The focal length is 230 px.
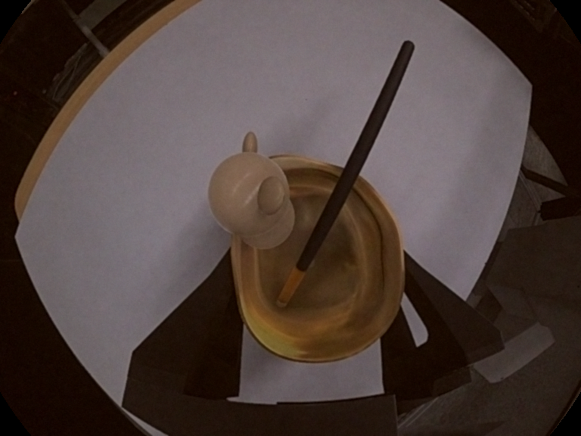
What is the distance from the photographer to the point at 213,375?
6.1cm

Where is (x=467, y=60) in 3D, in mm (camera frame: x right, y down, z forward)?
(259, -229, 214)

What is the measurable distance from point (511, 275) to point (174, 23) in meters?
0.740

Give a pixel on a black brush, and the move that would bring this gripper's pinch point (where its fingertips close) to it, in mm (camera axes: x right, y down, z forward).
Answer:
(306, 258), offset (-3, 8, -5)

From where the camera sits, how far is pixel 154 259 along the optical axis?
18.0 cm

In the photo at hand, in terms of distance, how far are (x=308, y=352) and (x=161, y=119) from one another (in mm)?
233

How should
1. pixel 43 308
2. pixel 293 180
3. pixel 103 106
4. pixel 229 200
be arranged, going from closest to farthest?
1. pixel 229 200
2. pixel 293 180
3. pixel 103 106
4. pixel 43 308

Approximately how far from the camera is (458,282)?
181 mm

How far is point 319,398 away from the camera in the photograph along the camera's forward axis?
0.168m

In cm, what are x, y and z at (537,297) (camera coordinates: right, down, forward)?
(44.8, 14.5, 23.2)

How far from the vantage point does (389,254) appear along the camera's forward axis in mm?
91

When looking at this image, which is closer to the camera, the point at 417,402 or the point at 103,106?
the point at 417,402

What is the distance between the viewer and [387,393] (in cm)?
7.2

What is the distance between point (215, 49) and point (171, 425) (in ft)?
0.985

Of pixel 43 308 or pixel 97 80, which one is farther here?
pixel 43 308

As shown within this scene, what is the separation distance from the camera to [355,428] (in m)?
0.036

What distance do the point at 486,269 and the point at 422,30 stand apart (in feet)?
1.753

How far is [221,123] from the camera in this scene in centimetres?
19.5
